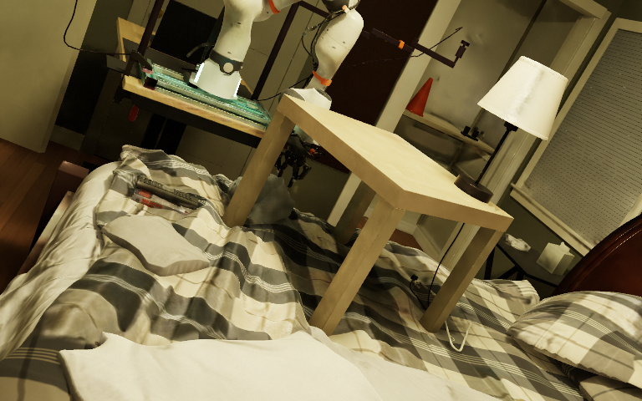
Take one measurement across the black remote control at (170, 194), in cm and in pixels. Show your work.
True span ≈ 18.1 cm
Endpoints: (136, 181), (197, 205)
Span in the image = √((197 − 136)² + (205 − 181)²) = 66 px
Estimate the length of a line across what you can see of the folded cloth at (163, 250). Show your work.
True span ≈ 21.0 cm
Endpoints: (122, 216), (190, 272)
Span in the image = √((190 − 122)² + (272 − 216)²) = 88 px
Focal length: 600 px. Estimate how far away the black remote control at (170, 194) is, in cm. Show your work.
Distance from the camera = focal length × true span ÷ span in the image = 600 × 18.1 ÷ 66 = 164.5 cm
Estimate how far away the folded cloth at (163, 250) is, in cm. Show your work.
Distance from the camera = focal length × true span ÷ span in the image = 600 × 21.0 ÷ 88 = 143.2 cm
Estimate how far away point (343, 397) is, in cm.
109.2
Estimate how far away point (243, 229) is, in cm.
176.4
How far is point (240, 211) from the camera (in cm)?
183.4
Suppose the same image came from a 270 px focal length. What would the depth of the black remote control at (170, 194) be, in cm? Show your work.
Distance from the camera = focal length × true span ÷ span in the image = 270 × 18.1 ÷ 66 = 74.0 cm
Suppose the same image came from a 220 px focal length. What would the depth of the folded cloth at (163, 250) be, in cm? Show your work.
Distance from the camera = focal length × true span ÷ span in the image = 220 × 21.0 ÷ 88 = 52.5 cm
